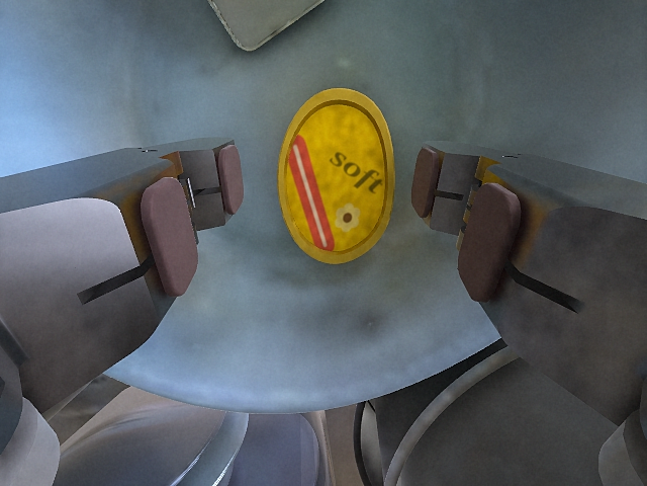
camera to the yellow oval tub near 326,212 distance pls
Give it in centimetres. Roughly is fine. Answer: 16 cm
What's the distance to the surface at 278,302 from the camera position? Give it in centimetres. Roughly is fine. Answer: 17 cm
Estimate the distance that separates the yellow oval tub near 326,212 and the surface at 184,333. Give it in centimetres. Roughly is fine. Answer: 10 cm
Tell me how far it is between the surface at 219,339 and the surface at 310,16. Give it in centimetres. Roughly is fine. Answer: 21 cm
